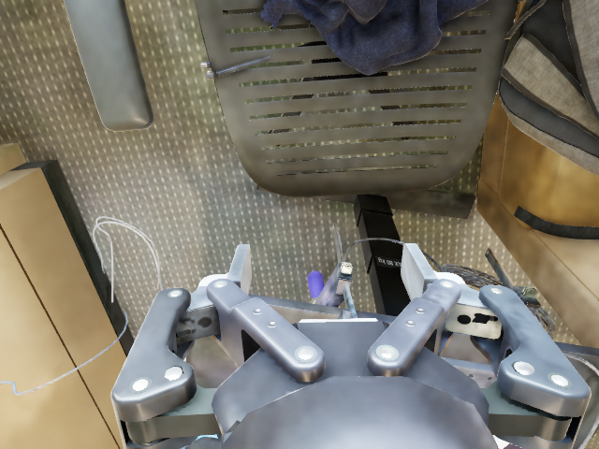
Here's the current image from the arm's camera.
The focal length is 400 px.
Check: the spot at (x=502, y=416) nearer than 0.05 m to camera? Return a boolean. False
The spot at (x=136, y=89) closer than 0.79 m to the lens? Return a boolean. True
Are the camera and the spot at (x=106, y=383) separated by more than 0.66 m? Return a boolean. True
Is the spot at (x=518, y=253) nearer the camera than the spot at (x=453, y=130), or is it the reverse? spot at (x=453, y=130)
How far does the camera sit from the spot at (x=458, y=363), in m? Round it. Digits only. 0.52
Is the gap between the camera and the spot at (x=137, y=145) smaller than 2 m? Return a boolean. True
